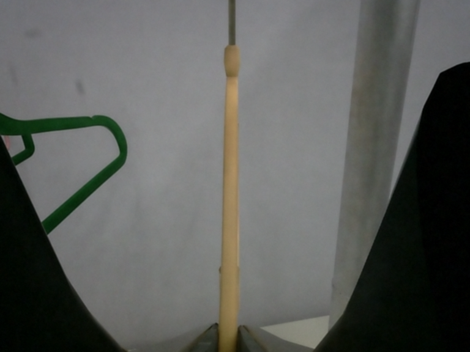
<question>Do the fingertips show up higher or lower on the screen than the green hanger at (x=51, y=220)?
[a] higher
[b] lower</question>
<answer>[b]</answer>
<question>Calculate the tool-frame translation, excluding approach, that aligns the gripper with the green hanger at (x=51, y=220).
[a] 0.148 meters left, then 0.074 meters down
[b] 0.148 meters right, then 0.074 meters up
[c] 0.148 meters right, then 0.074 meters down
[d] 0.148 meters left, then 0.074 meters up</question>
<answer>[a]</answer>
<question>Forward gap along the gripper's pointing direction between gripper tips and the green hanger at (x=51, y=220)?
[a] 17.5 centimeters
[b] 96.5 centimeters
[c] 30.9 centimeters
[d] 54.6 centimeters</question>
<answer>[a]</answer>
